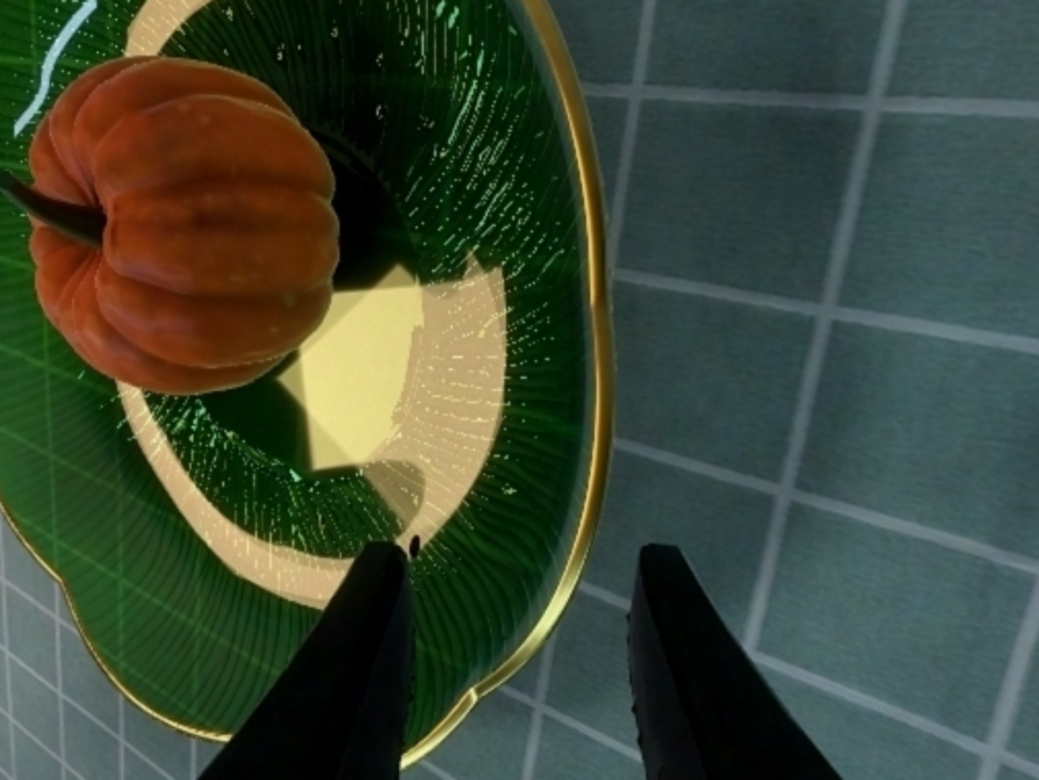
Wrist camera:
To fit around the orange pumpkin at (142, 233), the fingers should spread 8 cm.
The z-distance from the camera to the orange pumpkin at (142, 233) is 16 cm.
